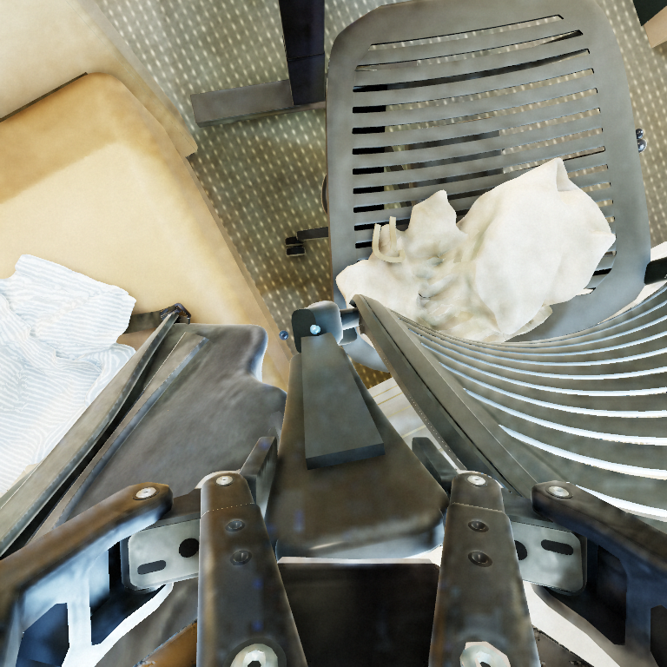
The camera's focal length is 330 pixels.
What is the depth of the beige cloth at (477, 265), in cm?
45.9
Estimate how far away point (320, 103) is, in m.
0.808
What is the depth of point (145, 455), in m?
0.288
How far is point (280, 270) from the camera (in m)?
0.886
